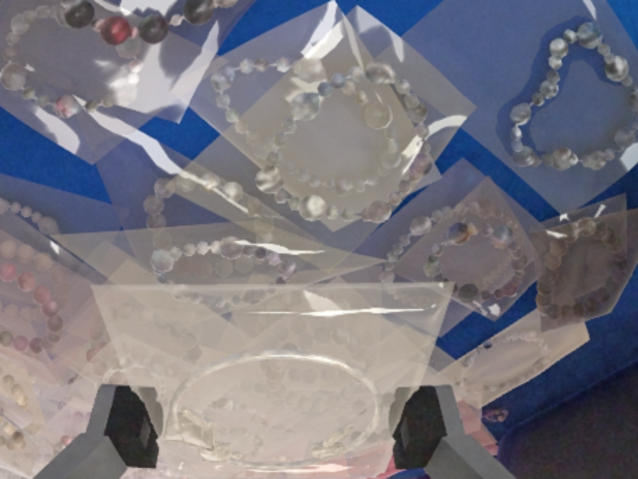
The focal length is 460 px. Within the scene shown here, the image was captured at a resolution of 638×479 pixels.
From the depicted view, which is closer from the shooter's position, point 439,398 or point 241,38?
point 439,398

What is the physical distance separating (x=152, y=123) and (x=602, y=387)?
0.347m

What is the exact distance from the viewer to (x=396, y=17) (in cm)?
13.1

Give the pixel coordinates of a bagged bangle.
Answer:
(336, 351)

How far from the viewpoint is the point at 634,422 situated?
0.824 ft

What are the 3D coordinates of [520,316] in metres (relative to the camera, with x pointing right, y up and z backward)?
(0.115, -0.042, -0.240)

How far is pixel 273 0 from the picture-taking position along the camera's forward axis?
4.95 inches

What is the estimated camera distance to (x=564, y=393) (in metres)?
0.318

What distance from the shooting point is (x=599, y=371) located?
11.71 inches

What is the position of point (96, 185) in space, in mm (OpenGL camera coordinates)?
(-89, 23, -167)

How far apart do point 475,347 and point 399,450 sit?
0.553 feet

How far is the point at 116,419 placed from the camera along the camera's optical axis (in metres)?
0.097

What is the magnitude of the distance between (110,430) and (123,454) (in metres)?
0.010

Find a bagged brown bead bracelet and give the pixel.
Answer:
(592,245)

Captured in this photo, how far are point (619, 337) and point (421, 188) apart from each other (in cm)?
20.9

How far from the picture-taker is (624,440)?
0.248 m

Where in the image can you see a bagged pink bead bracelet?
(9,311)

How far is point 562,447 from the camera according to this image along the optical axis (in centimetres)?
28.7
